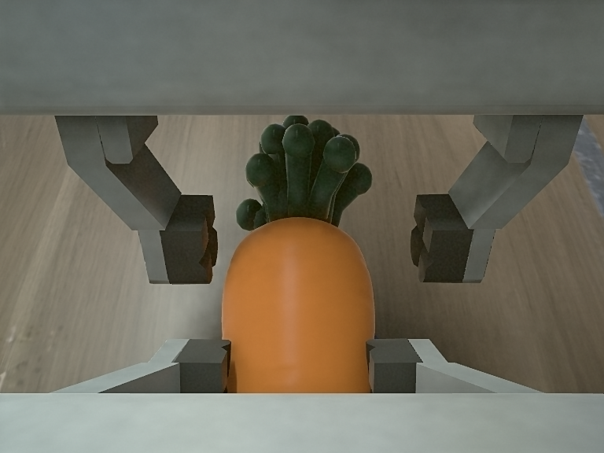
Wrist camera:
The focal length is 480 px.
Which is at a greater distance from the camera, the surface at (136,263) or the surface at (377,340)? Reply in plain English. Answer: Looks like the surface at (136,263).
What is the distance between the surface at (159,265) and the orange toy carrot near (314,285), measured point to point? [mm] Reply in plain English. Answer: Roughly 38 mm.
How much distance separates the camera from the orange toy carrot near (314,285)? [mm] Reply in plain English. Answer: Close to 104 mm.
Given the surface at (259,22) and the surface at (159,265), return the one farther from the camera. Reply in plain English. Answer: My answer is the surface at (159,265).
